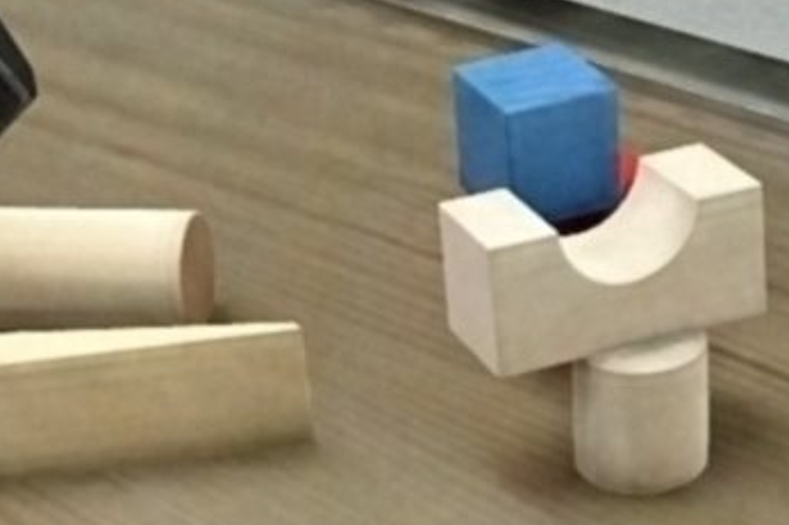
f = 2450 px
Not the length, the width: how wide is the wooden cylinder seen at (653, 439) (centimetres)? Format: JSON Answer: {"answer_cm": 2.8}
